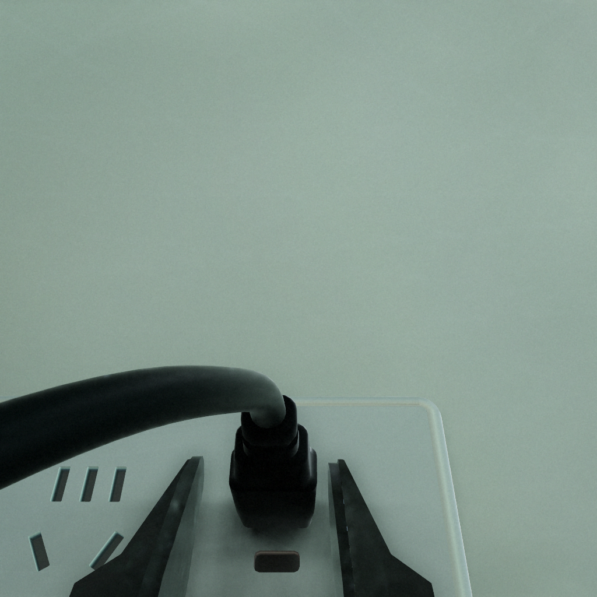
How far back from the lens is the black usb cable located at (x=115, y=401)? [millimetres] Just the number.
44

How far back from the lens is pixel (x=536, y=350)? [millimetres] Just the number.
154

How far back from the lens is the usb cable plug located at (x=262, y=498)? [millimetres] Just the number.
104

